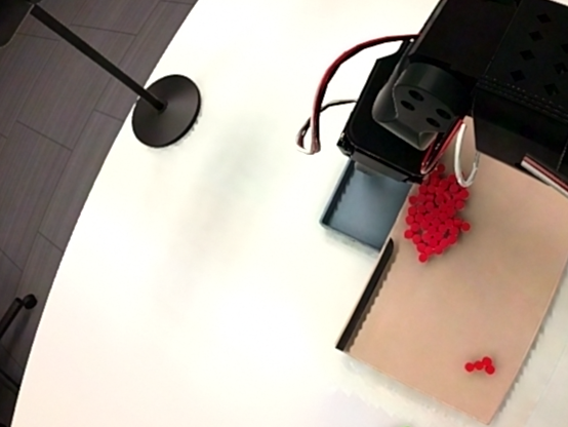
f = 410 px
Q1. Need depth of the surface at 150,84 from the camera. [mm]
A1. approx. 361 mm

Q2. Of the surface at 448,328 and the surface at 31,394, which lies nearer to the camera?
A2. the surface at 448,328

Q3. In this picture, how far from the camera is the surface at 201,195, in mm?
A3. approx. 324 mm

